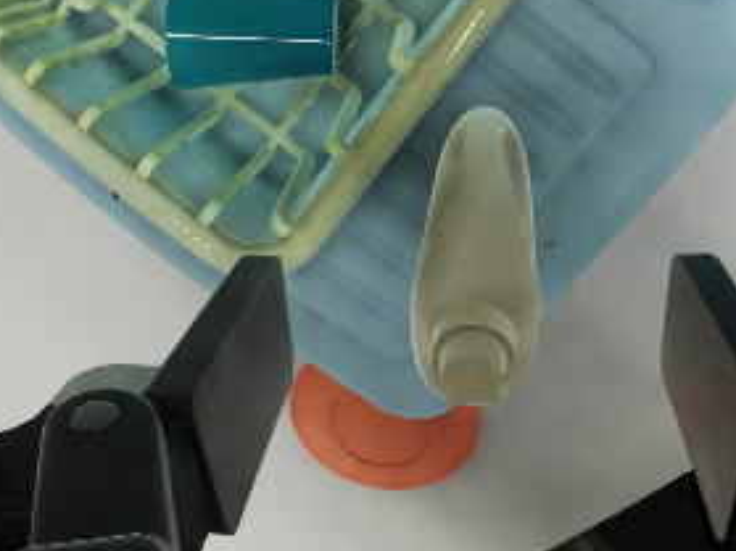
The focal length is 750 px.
Input: Identify the one closer to the camera: the soap bottle located at column 491, row 267 or the teal tumbler located at column 286, row 27.
Output: the soap bottle
Input: How far into the scene is pixel column 286, row 483, counting from the camera? In centimetres, please.
Output: 41.3 centimeters
Input: how far past pixel column 415, row 64 is pixel column 101, row 88, depth-wise
In centimetres, please.
Output: 6.1 centimeters
Input: Along the viewing direction, how far away is pixel column 536, row 462? In centimetres, please.
Output: 38.0 centimeters
Input: Please tell me the depth of pixel column 331, row 251 as seen from the camera. In centimetres, please.
Output: 22.9 centimeters
Input: please estimate depth for pixel column 708, row 457
In centimetres, please.
Output: 8.3 centimeters
Input: Depth reading at pixel column 444, row 304? In centimetres, please.
Output: 14.8 centimeters
Input: Estimate, in the real 3D scene, the distance from the teal tumbler located at column 286, row 27 to the soap bottle located at column 491, row 267. In centimetres, please.
Output: 11.8 centimeters
